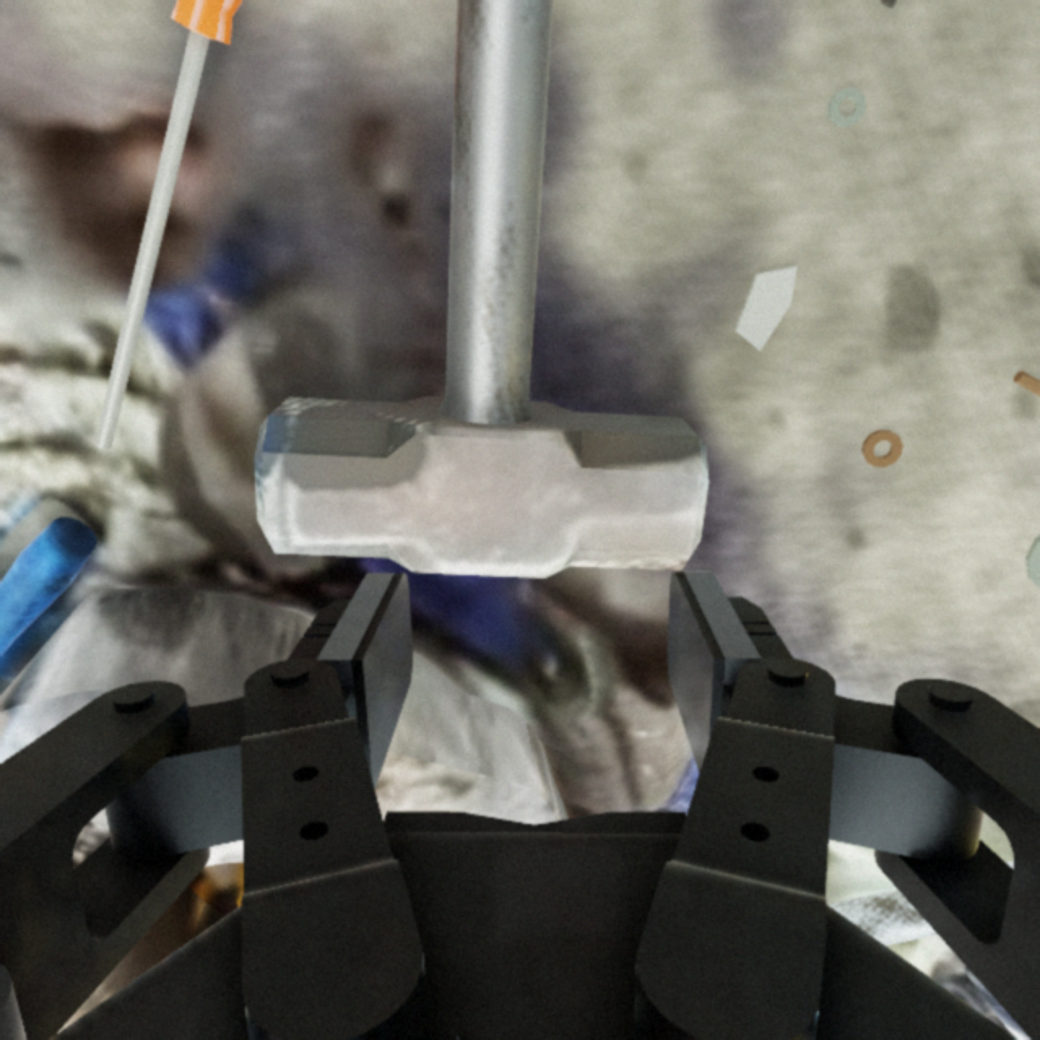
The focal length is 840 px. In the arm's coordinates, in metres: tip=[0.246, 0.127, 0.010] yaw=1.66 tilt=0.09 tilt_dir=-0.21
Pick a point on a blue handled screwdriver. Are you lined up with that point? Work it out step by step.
Blue handled screwdriver: pixel (64, 551)
Where the gripper would land: (546, 503)
Gap right in the image ≈ -0.143 m
Gap up in the image ≈ -0.024 m
Image right, in the arm's axes = (cos(yaw), sin(yaw)) = (cos(1.66), sin(1.66)) = (-0.089, 0.996)
Image up, in the arm's axes = (-sin(yaw), cos(yaw)) = (-0.996, -0.089)
Move = gap right * image right + gap up * image up = -0.143 * (-0.089, 0.996) + (-0.024) * (-0.996, -0.089) = (0.037, -0.140) m
Goal = tip + move = (0.246, 0.127) + (0.037, -0.140) = (0.283, -0.013) m
Length of the move = sqrt(0.037^2 + (-0.140)^2) = 0.145 m
Lined up (within 0.02 m)? 0.145 >= 0.02, so no
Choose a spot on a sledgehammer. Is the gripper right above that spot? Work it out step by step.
Sledgehammer: pixel (439, 467)
Where the gripper would land: (546, 503)
Gap right in the image ≈ -0.026 m
Gap up in the image ≈ 0.010 m
Image right, in the arm's axes = (cos(yaw), sin(yaw)) = (cos(1.66), sin(1.66)) = (-0.089, 0.996)
Image up, in the arm's axes = (-sin(yaw), cos(yaw)) = (-0.996, -0.089)
Move = gap right * image right + gap up * image up = -0.026 * (-0.089, 0.996) + 0.010 * (-0.996, -0.089) = (-0.008, -0.027) m
Goal = tip + move = (0.246, 0.127) + (-0.008, -0.027) = (0.238, 0.100) m
Length of the move = sqrt((-0.008)^2 + (-0.027)^2) = 0.028 m
Lined up (within 0.02 m)? 0.028 >= 0.02, so no
